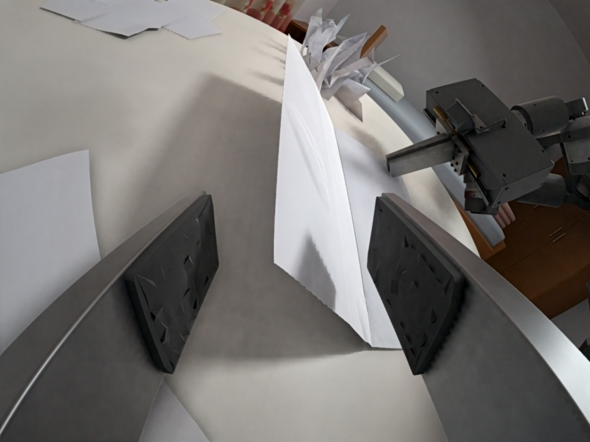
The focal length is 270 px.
Query: What depth would a depth sensor at the camera report for the folded paper crane at 353,81?
Result: approximately 326 millimeters
Query: Measure point 473,81 to point 532,167, straight line.
Result: approximately 145 millimeters
Query: So how far away from us is point 532,167 in this picture?
Result: approximately 184 millimeters
Query: I need the actual distance from the folded paper crane at 353,81 to point 269,227, not the on-screen one.
Result: approximately 286 millimeters
Query: Which is further into the scene, point 43,137 or point 570,106?
Result: point 570,106
